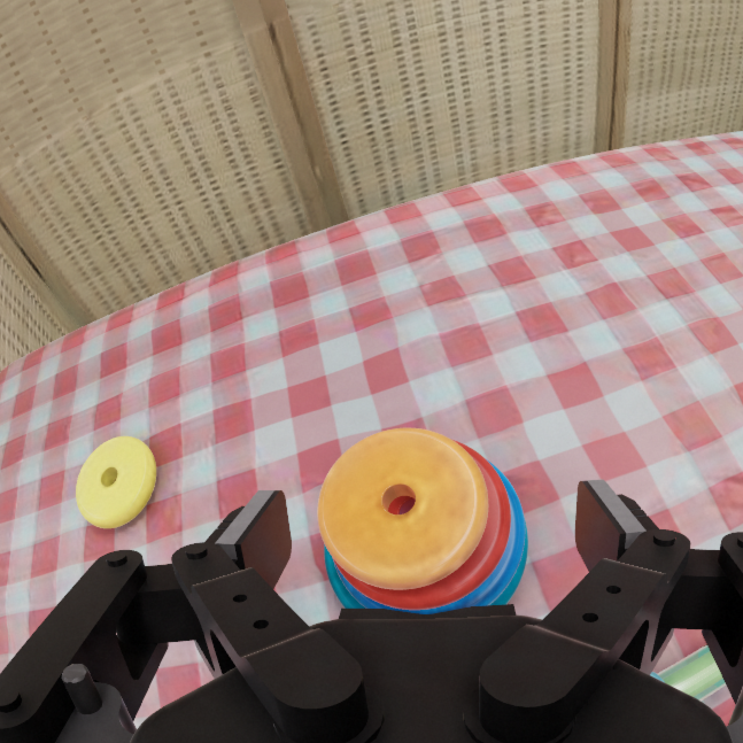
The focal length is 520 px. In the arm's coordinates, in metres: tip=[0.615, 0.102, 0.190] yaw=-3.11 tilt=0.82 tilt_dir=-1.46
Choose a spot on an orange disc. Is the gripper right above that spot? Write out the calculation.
Orange disc: at (370, 489)
Spot straight below the gripper: (457, 589)
Gap right in the image ≈ -0.040 m
Gap up in the image ≈ 0.048 m
Image right, in the arm's axes = (cos(yaw), sin(yaw)) = (cos(-3.11), sin(-3.11)) = (-1.000, -0.032)
Image up, in the arm's axes = (-sin(yaw), cos(yaw)) = (0.032, -1.000)
Move = gap right · image right + gap up · image up = -0.040 · (-1.000, -0.032) + 0.048 · (0.032, -1.000) = (0.042, -0.047) m
Target = tip + move = (0.615, 0.102) + (0.042, -0.047) = (0.657, 0.055) m
Length of the move = √(0.042² + (-0.047)²) = 0.063 m
Lined up (within 0.02 m)? 0.063 ≥ 0.02, so no
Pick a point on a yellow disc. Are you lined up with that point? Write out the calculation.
Yellow disc: at (106, 504)
Spot straight below the gripper: (457, 589)
Gap right in the image ≈ -0.252 m
Gap up in the image ≈ 0.063 m
Image right, in the arm's axes = (cos(yaw), sin(yaw)) = (cos(-3.11), sin(-3.11)) = (-1.000, -0.032)
Image up, in the arm's axes = (-sin(yaw), cos(yaw)) = (0.032, -1.000)
Move = gap right · image right + gap up · image up = -0.252 · (-1.000, -0.032) + 0.063 · (0.032, -1.000) = (0.254, -0.055) m
Target = tip + move = (0.615, 0.102) + (0.254, -0.055) = (0.869, 0.047) m
Length of the move = √(0.254² + (-0.055)²) = 0.260 m
Lined up (within 0.02 m)? 0.260 ≥ 0.02, so no
